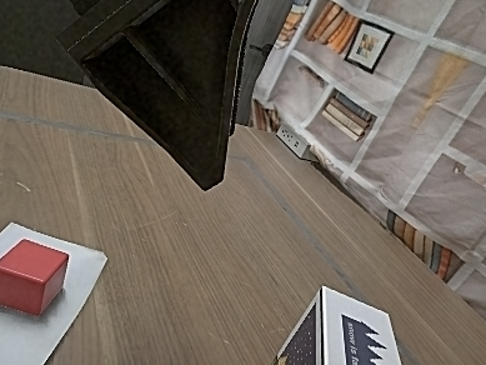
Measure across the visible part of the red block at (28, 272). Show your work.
Actual size ≈ 5.6 cm
Edge pixels: (16, 309), (38, 243)
Apparent size = √((38 - 16)² + (309 - 243)²) = 70 px
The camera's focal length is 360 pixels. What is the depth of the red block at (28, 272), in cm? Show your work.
Depth = focal length × actual size / apparent size = 360 × 5.6 / 70 = 28.8 cm
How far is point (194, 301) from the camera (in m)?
0.40
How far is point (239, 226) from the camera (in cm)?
56.5
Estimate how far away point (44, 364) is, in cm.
28.2
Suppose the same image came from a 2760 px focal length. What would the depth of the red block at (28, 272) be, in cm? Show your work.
Depth = focal length × actual size / apparent size = 2760 × 5.6 / 70 = 220.8 cm
